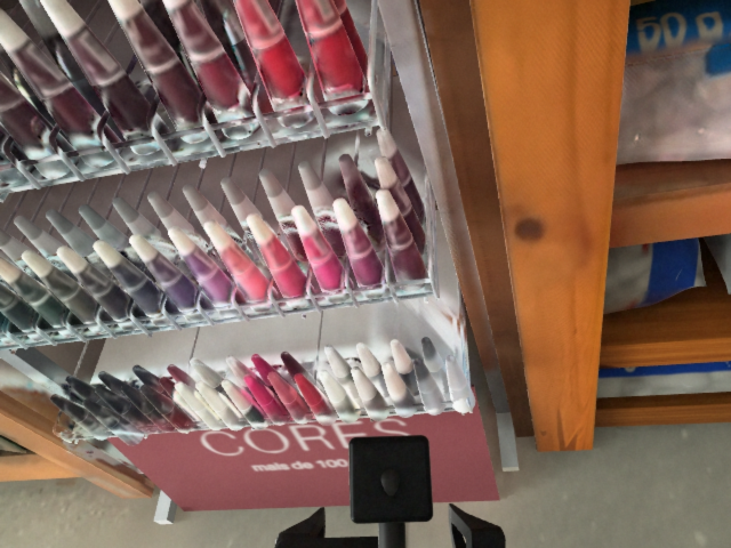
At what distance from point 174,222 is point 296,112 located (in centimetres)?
18.4

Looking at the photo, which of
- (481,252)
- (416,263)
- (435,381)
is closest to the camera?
(416,263)

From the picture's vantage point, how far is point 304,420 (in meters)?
0.59

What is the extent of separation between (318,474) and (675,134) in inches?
22.69

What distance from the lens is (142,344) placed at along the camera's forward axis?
2.401ft

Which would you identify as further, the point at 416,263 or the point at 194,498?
the point at 194,498

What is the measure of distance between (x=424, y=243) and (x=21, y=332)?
33.6 cm

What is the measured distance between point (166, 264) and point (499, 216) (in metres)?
0.24

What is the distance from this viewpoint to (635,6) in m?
0.36

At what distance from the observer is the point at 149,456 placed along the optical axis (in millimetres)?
755

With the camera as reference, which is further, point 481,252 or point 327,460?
point 327,460

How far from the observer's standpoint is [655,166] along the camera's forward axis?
0.42m

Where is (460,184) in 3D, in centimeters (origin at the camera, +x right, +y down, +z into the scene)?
(6.8, -6.4, 40.7)

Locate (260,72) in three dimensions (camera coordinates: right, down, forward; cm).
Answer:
(-5.0, -9.7, 27.7)

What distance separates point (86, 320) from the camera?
452 mm

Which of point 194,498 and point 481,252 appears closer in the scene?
point 481,252

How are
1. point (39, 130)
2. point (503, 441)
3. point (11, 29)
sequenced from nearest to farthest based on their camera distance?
point (11, 29) → point (39, 130) → point (503, 441)

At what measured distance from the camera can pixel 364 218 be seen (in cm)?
41.2

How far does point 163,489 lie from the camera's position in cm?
82.2

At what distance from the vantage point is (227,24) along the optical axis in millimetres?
278

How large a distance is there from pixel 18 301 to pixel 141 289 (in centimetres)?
11.4

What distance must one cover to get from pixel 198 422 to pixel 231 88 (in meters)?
0.43

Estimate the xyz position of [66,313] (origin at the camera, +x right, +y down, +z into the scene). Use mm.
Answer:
(-235, 31, 453)
